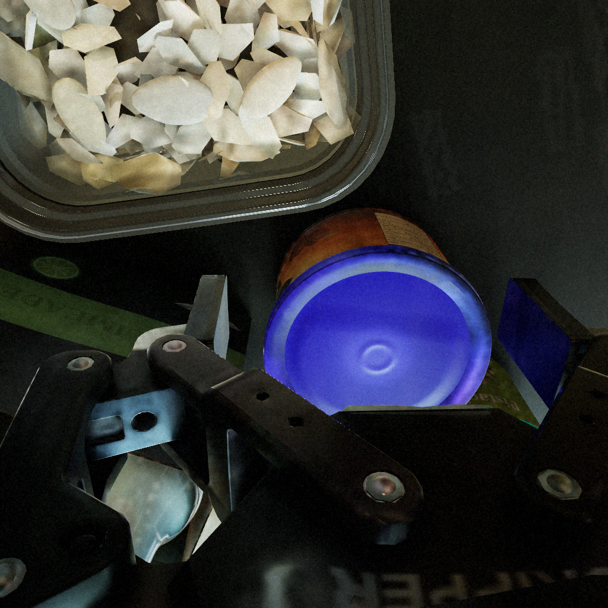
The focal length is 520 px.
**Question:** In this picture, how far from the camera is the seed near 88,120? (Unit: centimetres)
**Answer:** Depth: 18.2 centimetres.

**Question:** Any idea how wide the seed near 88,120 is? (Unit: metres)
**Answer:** About 0.014 metres across.

